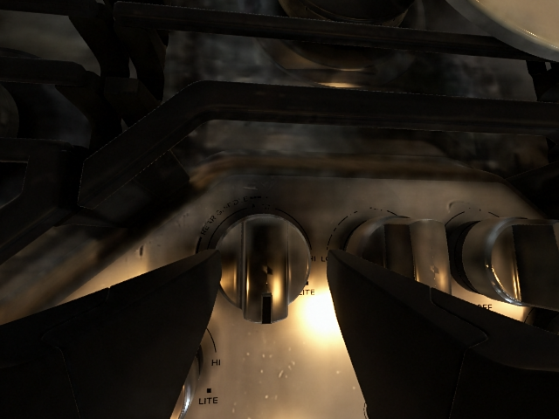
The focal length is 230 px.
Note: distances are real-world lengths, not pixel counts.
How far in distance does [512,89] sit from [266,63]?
0.211 meters

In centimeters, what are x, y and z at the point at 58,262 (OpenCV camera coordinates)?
(-13.4, 3.2, 13.7)

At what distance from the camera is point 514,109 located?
0.362 feet

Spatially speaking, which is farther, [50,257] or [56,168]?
[50,257]

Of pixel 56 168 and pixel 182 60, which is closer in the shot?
pixel 56 168

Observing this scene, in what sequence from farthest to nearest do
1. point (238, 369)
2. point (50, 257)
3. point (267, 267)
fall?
point (50, 257) > point (238, 369) > point (267, 267)

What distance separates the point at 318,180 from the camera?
0.124 m

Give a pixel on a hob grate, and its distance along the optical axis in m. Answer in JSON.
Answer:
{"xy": [148, 141], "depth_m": 0.090}

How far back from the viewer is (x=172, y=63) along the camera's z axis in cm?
16.8

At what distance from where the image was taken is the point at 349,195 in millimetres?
125

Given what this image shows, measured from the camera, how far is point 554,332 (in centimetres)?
11.9

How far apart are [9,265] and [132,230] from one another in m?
0.087

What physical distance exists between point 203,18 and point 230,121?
66mm

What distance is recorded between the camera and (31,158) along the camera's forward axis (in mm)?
85

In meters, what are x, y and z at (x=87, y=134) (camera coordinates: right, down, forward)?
(-0.130, -0.051, 0.153)

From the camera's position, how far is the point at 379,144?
173 mm

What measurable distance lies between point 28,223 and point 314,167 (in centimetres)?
12.3

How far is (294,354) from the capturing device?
0.373ft
